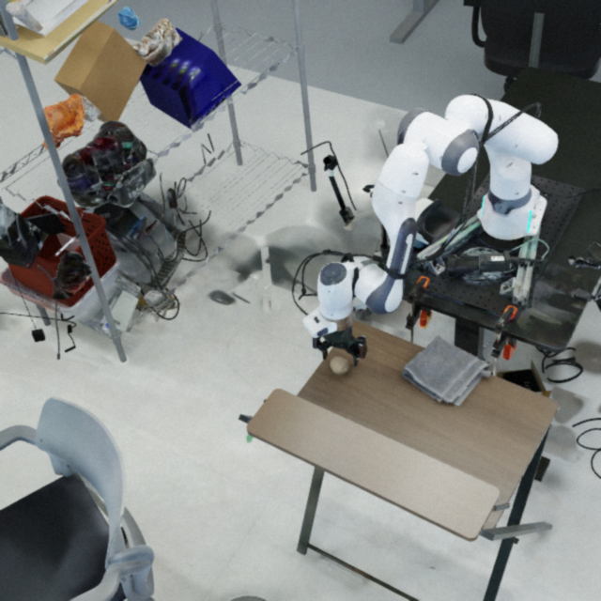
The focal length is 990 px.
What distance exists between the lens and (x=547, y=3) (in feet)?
12.33

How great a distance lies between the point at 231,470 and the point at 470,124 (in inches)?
60.98

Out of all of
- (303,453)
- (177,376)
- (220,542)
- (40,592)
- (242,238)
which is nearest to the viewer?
(303,453)

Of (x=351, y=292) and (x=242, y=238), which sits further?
(x=242, y=238)

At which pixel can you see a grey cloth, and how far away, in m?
(454, 377), 2.661 m

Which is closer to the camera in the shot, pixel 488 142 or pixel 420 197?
pixel 488 142

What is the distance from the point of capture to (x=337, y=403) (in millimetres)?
2669

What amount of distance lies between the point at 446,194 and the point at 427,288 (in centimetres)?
42.9

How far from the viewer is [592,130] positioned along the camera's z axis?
3279 millimetres

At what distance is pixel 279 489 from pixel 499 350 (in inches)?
39.02

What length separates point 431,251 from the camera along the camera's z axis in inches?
113.62

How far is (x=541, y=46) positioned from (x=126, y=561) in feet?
8.56

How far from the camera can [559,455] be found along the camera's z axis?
3325 mm

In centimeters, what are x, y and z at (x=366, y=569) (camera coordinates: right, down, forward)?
(20.7, 84.1, 310.3)

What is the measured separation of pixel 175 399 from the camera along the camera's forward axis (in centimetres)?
363.0

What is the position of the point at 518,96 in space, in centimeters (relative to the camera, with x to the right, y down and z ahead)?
(75.7, -70.8, 344.2)

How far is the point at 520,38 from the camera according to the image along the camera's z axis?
3.94 metres

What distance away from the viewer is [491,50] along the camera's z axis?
413.6 cm
